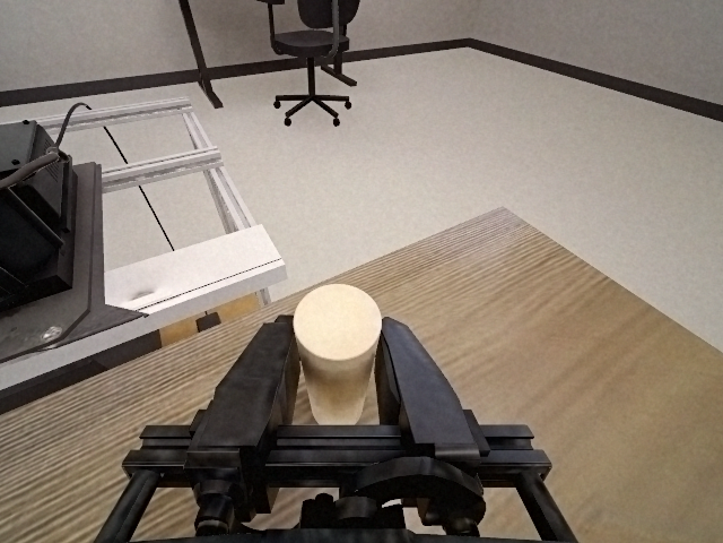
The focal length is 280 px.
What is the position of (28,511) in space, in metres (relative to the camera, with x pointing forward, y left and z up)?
(0.116, 0.157, -0.113)

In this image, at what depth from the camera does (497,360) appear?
194 millimetres

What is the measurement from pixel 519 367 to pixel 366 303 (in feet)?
0.485

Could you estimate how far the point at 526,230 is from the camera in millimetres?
288

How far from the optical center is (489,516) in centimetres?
14.0

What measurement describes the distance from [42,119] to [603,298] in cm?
72.9

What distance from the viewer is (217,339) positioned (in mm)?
181

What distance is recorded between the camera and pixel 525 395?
0.592 ft

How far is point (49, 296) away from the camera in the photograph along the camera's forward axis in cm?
18.3

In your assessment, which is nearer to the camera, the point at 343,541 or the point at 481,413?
the point at 343,541

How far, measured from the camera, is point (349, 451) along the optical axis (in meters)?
0.068

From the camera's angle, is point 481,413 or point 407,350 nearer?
point 407,350

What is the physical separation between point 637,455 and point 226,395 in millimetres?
218

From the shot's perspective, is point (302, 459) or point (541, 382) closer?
point (302, 459)

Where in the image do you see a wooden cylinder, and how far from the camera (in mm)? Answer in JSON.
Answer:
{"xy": [345, 362], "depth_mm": 84}

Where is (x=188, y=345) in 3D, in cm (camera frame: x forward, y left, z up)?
(17.6, 11.7, -5.0)

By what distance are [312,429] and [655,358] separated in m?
0.250

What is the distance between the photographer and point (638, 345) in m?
0.213
